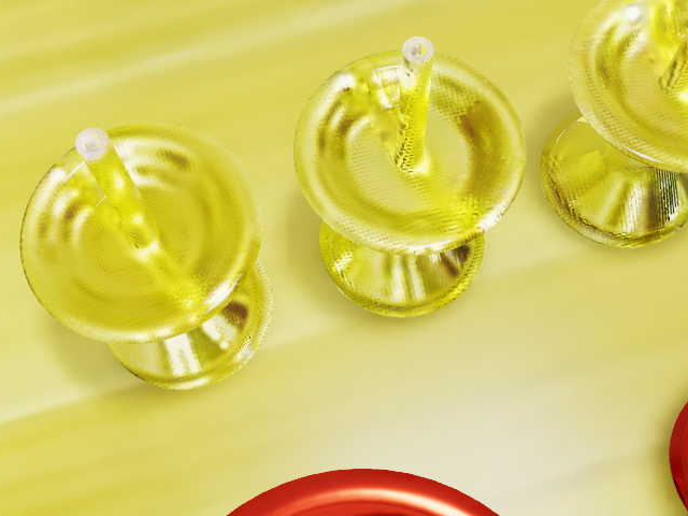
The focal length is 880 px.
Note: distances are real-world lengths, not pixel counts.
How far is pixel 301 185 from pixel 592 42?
0.357 feet

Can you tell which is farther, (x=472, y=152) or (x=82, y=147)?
(x=472, y=152)

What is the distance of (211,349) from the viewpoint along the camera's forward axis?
32.2 cm

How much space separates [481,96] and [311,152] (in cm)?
5.8

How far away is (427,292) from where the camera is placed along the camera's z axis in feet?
1.084

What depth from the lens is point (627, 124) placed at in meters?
0.281

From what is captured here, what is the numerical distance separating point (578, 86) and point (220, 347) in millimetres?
155

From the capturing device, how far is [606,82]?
0.290 meters

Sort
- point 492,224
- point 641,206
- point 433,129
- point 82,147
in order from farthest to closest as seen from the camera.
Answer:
point 641,206 → point 433,129 → point 492,224 → point 82,147

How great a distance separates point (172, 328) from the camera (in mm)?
256

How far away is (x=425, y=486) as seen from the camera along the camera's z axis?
0.471 feet

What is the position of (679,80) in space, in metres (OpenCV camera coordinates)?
(0.109, -0.058, 0.282)

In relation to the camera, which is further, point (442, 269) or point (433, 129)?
point (442, 269)

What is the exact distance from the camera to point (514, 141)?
275 millimetres

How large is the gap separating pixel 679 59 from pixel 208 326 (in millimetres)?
183

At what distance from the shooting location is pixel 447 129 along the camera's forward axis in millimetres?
286

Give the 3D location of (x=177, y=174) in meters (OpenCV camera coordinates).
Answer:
(-0.053, -0.026, 0.281)
